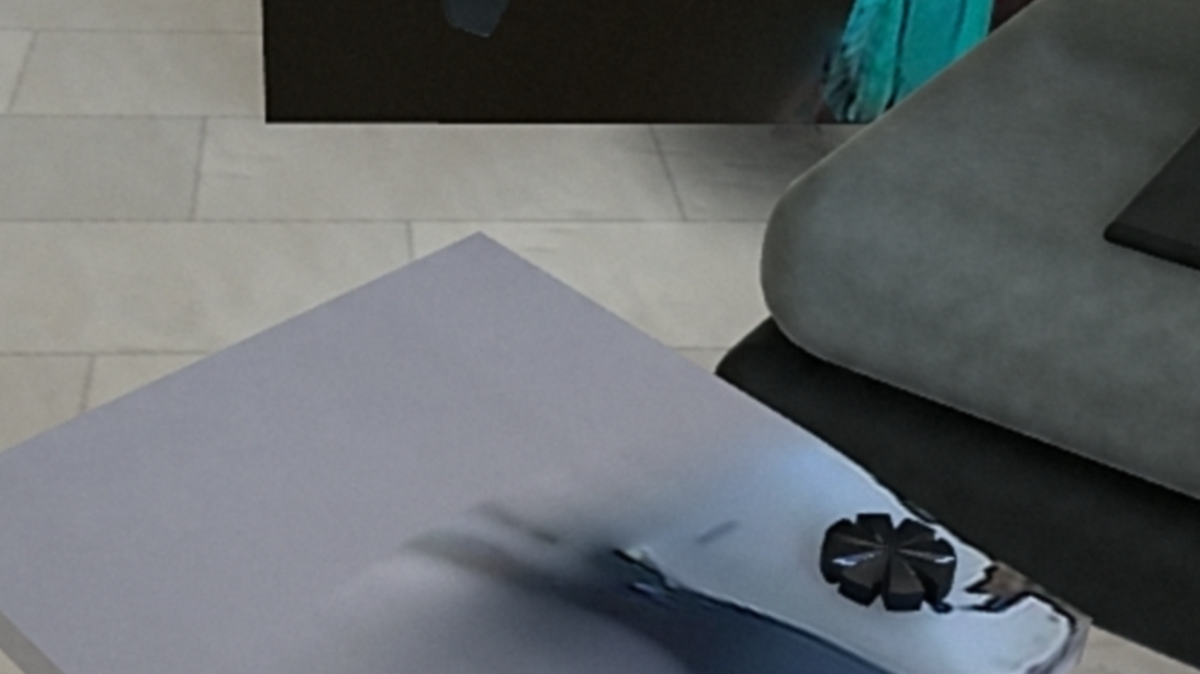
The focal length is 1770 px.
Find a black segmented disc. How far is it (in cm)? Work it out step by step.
Location: (892, 558)
Edges: (820, 550), (953, 574)
Apparent size = √((953 - 820)² + (574 - 550)²) = 135 px
Actual size ≈ 3.3 cm
Distance from the camera = focal length · actual size / apparent size = 1770 · 3.3 / 135 = 43.3 cm
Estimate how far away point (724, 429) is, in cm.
50.8
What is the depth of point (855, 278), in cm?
71.4
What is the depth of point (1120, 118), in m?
0.788
